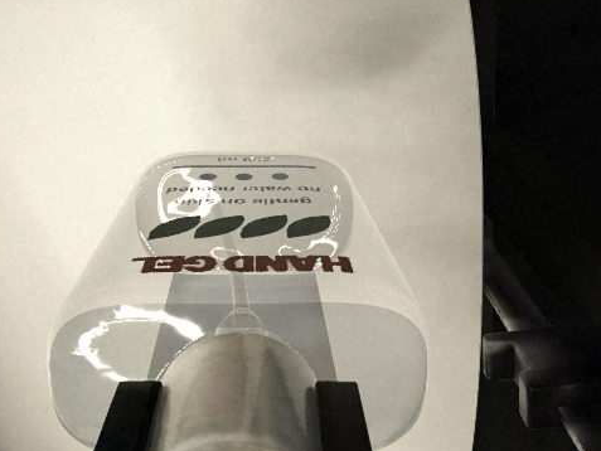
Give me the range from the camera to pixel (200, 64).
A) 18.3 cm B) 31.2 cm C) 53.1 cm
B
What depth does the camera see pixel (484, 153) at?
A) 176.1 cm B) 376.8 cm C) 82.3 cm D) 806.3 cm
C
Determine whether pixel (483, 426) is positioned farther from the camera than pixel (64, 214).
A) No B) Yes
B
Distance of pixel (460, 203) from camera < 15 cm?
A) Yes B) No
B
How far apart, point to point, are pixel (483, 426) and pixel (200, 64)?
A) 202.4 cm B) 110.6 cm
B
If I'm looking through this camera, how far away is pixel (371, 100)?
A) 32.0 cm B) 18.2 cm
A
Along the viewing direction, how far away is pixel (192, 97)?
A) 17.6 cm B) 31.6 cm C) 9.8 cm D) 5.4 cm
B
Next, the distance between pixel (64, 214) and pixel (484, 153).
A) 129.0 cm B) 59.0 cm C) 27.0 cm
B
